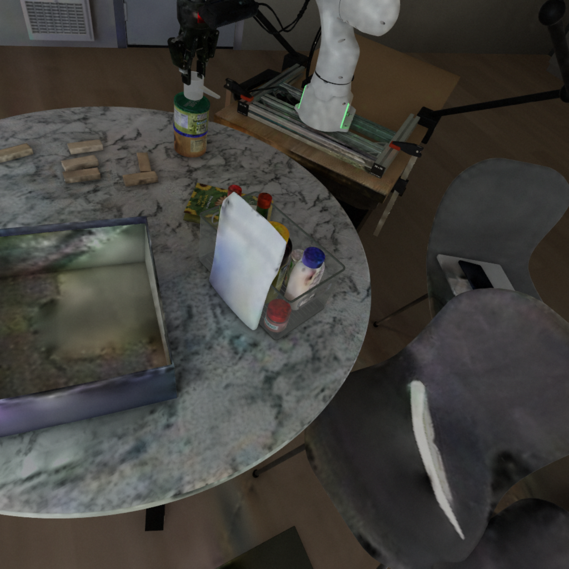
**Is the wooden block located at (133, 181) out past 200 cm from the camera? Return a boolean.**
False

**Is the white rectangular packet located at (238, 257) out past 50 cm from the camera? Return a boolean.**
True

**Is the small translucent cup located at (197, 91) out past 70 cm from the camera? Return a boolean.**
True

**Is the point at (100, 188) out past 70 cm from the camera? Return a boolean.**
True

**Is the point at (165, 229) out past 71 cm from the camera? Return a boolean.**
True

